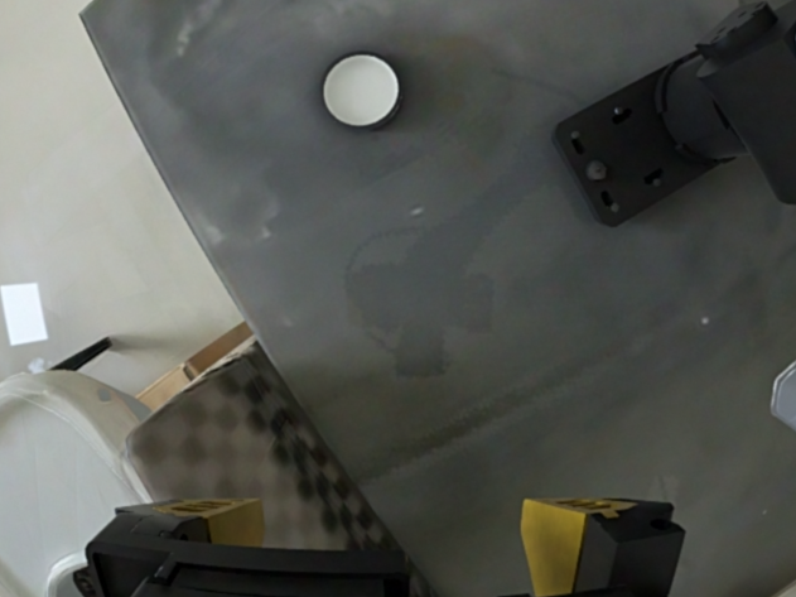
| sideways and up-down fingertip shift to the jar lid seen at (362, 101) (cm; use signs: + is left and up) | (1.6, 19.9) |
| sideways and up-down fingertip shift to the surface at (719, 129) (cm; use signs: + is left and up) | (-16.6, 17.0) |
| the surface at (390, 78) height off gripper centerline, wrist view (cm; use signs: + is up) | 21.3 |
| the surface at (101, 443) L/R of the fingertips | left |
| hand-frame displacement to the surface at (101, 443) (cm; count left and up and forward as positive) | (27.2, -5.9, 22.6) |
